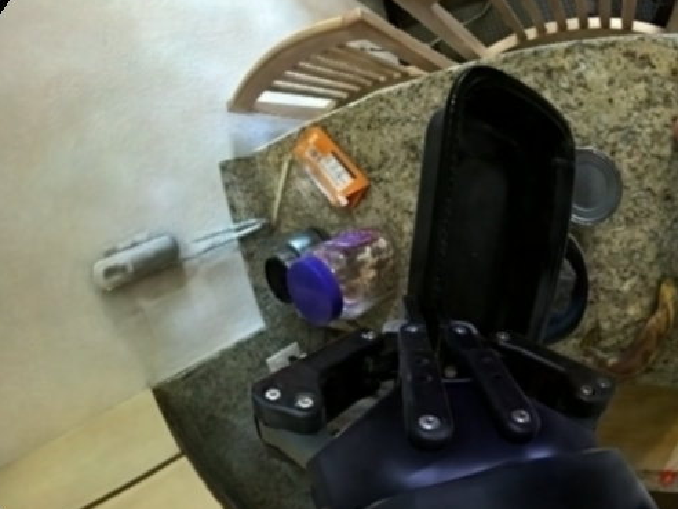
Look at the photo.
Along where the gripper points, the separation between its tips and the clear jar near (370, 257) is 0.323m.
Measured sideways from the fingers, the position of the clear jar near (370, 257) is 0.033m to the left.
